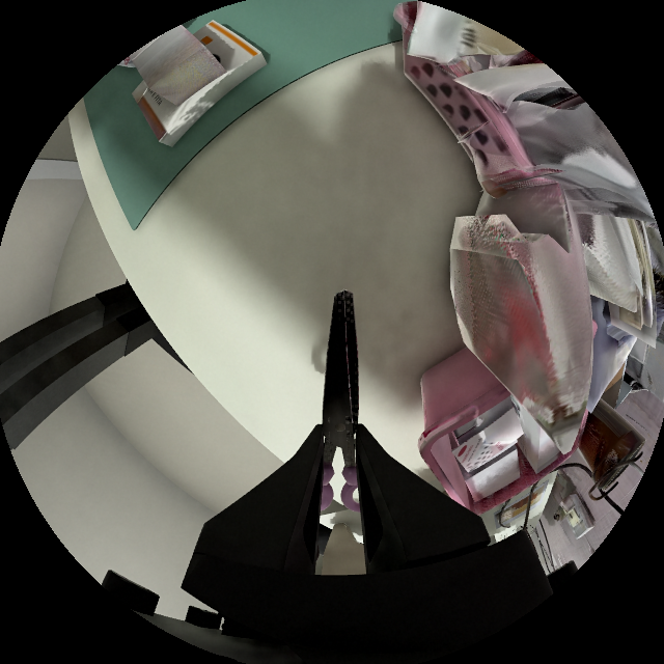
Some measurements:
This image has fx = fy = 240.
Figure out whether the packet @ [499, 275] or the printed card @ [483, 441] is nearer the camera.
The packet.
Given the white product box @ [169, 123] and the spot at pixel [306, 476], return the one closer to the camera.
The spot at pixel [306, 476].
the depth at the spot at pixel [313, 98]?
11.4 centimeters.
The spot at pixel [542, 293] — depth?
7.1 centimeters.
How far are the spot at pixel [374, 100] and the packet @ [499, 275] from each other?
15.4 centimeters.
